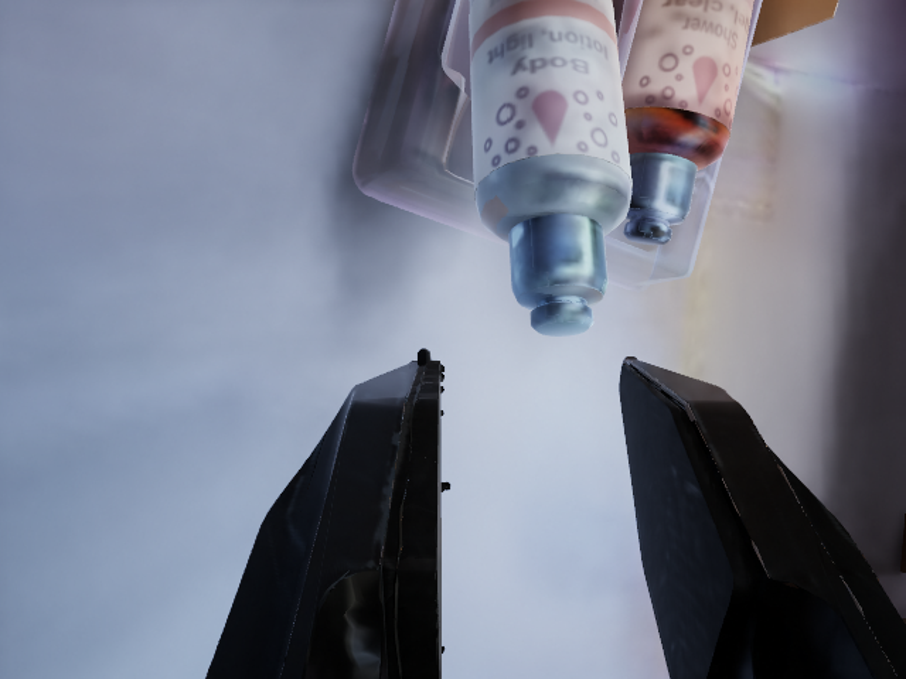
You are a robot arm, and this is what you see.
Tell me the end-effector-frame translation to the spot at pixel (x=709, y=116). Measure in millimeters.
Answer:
Move the gripper 42 millimeters to the right, 29 millimeters up and 56 millimeters forward.
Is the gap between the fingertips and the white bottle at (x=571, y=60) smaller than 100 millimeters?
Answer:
yes
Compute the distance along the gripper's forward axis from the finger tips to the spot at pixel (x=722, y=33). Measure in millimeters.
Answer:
The spot at pixel (x=722, y=33) is 65 millimeters ahead.
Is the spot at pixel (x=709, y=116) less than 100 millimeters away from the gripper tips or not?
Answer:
yes
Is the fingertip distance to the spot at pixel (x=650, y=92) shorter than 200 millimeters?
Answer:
yes
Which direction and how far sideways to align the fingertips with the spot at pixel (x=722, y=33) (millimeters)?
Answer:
Maybe 44 millimeters to the right.
